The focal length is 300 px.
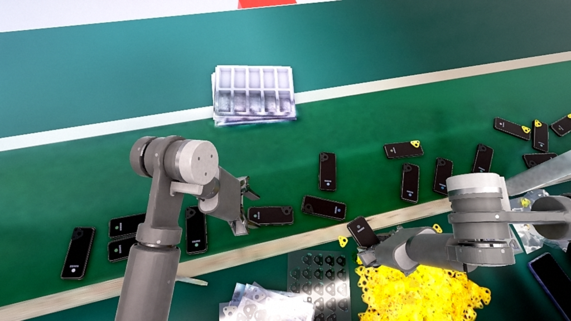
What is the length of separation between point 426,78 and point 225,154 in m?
0.711

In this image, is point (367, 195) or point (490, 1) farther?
point (490, 1)

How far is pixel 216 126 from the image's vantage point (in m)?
0.838

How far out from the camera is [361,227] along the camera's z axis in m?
0.681

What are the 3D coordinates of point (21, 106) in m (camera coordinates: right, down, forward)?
(-0.723, -0.149, 0.809)

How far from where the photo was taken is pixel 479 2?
1.184 meters

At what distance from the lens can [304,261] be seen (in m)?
0.707

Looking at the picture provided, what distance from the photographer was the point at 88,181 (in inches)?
29.21

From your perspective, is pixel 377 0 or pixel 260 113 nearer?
pixel 260 113

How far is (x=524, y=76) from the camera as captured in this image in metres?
1.039

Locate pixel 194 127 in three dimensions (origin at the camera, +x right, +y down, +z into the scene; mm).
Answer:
(-256, -92, 833)

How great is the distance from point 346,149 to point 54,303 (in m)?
0.777

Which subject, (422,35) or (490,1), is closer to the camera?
(422,35)

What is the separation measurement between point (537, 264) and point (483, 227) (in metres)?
0.630

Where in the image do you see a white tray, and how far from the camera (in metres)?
[271,94], 0.880 metres

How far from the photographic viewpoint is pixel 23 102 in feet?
2.669

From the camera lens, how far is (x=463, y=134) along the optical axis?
35.84 inches

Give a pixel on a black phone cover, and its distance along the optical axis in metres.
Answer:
(195,222), 0.717 metres

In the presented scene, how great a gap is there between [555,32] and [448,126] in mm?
711
